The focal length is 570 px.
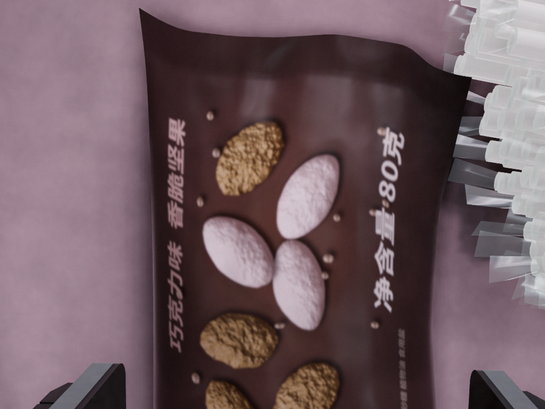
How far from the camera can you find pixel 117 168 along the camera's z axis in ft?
0.604

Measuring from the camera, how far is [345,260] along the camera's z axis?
154 mm

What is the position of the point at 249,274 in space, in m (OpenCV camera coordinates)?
(-0.006, 0.019, 0.155)

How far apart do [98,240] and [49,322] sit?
0.032 meters

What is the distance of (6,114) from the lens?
184 mm

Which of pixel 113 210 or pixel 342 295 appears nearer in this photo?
pixel 342 295

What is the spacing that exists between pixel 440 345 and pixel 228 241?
8.2 cm

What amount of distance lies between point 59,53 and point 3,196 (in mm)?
49

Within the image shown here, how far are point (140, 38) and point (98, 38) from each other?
0.013 metres

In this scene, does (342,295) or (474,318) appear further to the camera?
(474,318)

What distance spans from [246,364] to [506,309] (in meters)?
0.088

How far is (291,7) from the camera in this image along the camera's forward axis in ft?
0.578

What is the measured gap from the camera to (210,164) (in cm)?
16.0

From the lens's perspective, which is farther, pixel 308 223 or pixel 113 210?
pixel 113 210

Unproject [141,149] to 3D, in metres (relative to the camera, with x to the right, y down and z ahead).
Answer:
(-0.041, -0.017, 0.183)

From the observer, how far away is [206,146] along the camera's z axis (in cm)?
16.0

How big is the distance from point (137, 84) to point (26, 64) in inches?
1.35

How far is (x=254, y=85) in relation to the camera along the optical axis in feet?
0.541

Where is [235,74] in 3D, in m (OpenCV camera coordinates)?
(-0.010, -0.037, 0.166)

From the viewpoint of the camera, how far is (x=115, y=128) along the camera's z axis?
18.3 centimetres

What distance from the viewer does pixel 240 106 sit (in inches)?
6.39
